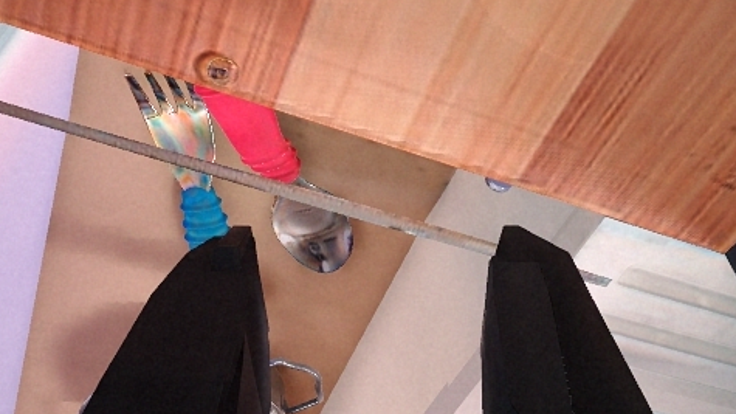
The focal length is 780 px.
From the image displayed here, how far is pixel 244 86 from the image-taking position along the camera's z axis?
0.550 feet

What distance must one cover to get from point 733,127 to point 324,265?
0.651ft

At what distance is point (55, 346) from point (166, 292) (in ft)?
1.005

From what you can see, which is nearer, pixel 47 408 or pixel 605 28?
pixel 605 28

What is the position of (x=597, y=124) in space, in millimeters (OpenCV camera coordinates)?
(52, -18, 173)

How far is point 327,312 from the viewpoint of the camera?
36.6cm

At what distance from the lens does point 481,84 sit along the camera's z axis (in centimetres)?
16.6

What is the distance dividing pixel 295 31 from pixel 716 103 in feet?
0.306

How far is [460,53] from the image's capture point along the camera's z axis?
0.161m

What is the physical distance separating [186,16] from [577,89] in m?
0.083

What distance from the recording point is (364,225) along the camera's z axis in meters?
0.334

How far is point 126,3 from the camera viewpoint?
0.510 feet

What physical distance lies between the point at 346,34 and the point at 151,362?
0.087 m

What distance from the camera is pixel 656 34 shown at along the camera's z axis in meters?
0.157

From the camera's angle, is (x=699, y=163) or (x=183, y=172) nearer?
(x=699, y=163)

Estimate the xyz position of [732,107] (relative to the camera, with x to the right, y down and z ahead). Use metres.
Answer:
(0.081, -0.022, 0.169)

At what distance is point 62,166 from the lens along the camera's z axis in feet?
1.030

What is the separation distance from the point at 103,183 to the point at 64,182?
1.5cm

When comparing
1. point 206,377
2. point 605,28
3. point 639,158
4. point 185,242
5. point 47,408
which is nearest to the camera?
point 206,377

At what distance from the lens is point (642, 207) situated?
0.189 m

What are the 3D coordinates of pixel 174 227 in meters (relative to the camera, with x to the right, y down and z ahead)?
(-0.082, 0.008, 0.334)

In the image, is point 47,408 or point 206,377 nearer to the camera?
point 206,377

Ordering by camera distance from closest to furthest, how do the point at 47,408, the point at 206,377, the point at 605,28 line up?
the point at 206,377
the point at 605,28
the point at 47,408
